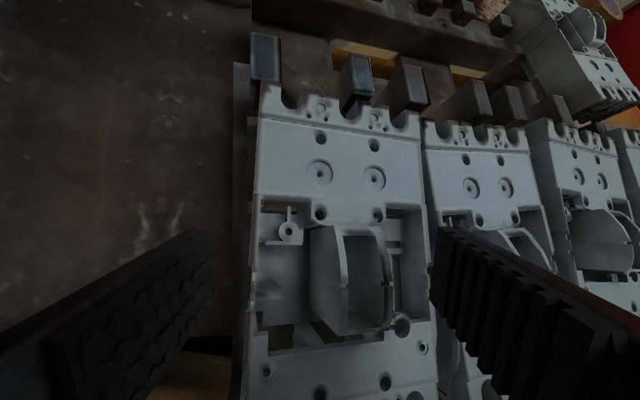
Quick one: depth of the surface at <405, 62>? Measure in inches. Around 8.6 inches
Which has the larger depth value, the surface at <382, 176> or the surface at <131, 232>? The surface at <131, 232>
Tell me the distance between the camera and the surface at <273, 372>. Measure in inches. Around 2.8 inches
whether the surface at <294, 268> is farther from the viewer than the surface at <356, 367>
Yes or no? Yes
